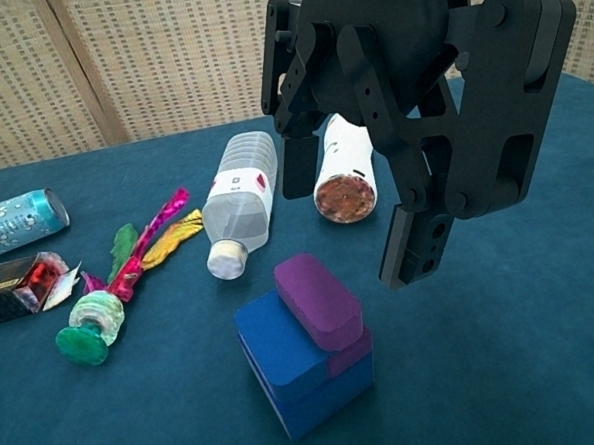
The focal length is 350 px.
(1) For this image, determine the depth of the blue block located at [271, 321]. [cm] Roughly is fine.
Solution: About 21 cm.
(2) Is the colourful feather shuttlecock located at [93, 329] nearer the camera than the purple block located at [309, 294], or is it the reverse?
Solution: The purple block is nearer the lens.
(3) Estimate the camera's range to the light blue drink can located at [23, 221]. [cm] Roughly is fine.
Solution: It's about 41 cm away.
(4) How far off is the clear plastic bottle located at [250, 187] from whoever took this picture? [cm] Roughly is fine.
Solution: 35 cm from the camera.
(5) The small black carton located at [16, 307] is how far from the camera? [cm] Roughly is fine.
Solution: Around 33 cm.
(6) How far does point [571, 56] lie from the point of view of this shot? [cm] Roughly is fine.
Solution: It's 72 cm away.
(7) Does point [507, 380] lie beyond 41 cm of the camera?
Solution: no
